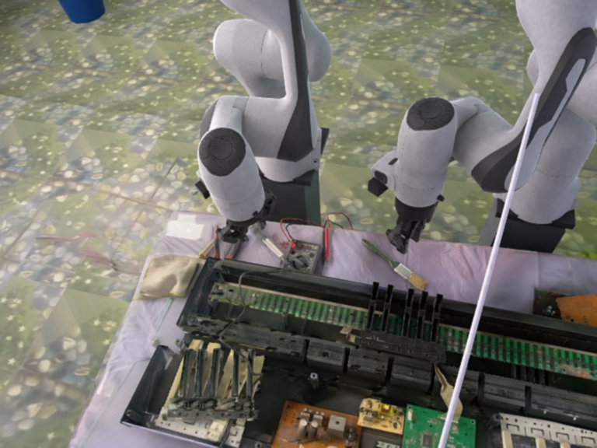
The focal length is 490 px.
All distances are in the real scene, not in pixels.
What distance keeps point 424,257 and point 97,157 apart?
1.69m

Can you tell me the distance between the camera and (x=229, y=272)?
107.8 centimetres

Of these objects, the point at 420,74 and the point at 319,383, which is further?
the point at 420,74

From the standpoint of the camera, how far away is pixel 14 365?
165.4 centimetres

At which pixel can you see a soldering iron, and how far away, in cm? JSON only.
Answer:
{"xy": [261, 235], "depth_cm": 113.9}

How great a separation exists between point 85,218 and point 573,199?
5.750 ft

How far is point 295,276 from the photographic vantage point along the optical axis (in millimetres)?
1036

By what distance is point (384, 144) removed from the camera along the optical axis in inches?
85.53

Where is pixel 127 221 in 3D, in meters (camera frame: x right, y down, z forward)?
(-0.694, -0.011, 1.987)

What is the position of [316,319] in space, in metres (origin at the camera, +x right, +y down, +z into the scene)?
(0.036, 0.189, 0.968)

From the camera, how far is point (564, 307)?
987 millimetres

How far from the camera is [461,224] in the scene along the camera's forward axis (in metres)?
1.84

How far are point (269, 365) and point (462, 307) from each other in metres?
0.40

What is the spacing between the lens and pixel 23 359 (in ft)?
5.46

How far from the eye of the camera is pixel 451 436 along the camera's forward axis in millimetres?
854

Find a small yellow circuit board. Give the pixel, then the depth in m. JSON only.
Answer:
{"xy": [393, 418], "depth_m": 0.882}

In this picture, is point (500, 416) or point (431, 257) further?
point (431, 257)

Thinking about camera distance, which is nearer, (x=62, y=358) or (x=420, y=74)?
(x=62, y=358)

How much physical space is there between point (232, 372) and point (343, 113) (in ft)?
5.48

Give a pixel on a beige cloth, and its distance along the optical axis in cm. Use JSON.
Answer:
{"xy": [179, 276], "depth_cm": 108.3}
